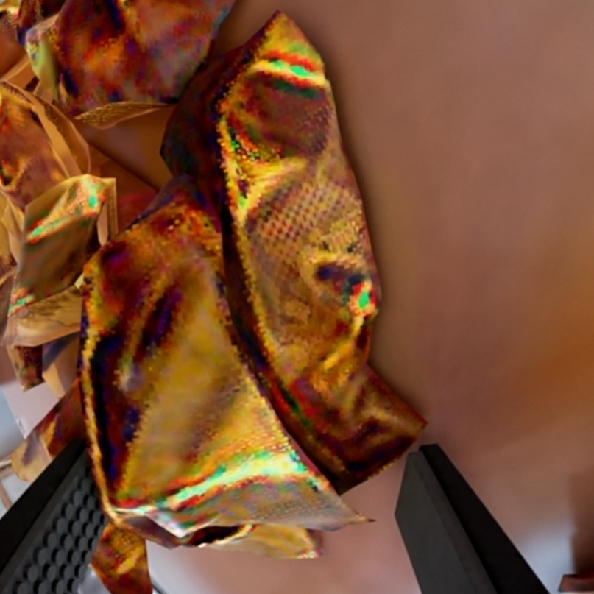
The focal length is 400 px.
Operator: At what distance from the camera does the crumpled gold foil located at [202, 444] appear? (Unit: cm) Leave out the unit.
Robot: 6.7
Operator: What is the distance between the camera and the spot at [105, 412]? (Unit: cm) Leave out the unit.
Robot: 5.8
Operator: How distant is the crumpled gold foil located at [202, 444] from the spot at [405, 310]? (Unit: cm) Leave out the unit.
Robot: 5.0
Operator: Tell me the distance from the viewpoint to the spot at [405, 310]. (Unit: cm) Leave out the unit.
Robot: 8.4
